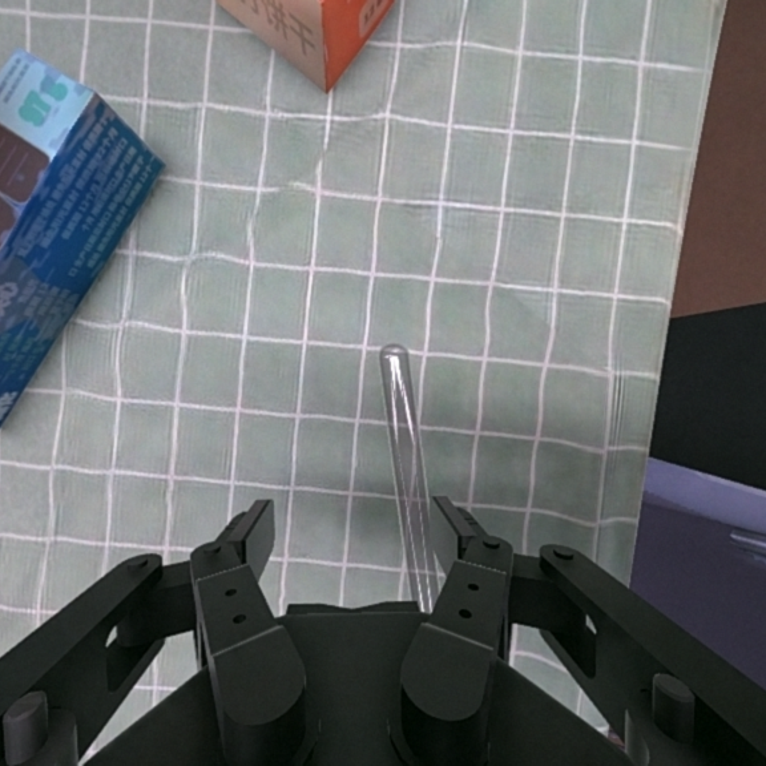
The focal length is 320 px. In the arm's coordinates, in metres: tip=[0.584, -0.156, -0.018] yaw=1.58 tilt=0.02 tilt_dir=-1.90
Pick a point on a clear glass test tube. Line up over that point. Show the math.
Clear glass test tube: pixel (420, 557)
Spot straight below the gripper: (353, 472)
Gap right in the picture: about 0.039 m
Gap up in the picture: about -0.045 m
Picture right, in the arm's axes = (cos(yaw), sin(yaw)) = (cos(1.58), sin(1.58)) = (-0.009, 1.000)
Picture up, in the arm's axes = (-sin(yaw), cos(yaw)) = (-1.000, -0.009)
Move = gap right * picture right + gap up * picture up = 0.039 * (-0.009, 1.000) + (-0.045) * (-1.000, -0.009) = (0.045, 0.039) m
Goal = tip + move = (0.584, -0.156) + (0.045, 0.039) = (0.629, -0.117) m
Length of the move = sqrt(0.045^2 + 0.039^2) = 0.060 m
Lined up before the move (within 0.02 m)? 0.060 >= 0.02, so no
